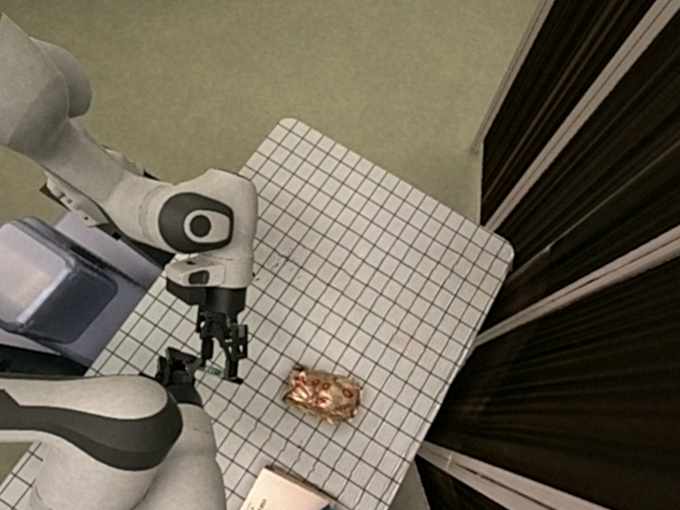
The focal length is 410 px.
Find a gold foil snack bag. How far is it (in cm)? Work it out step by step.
Position in the image: (344, 394)
Opposite edges: (288, 384), (358, 406)
Size in pixels = √((358 − 288)² + (406 − 384)²) = 73 px
Real size ≈ 15.9 cm
Distance = focal length × real size / size in pixels = 410 × 15.9 / 73 = 89.3 cm
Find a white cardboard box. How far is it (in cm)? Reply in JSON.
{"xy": [273, 488], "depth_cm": 80.2}
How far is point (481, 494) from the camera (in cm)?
71.7
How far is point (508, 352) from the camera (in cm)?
110.2
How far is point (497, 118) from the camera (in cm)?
164.1
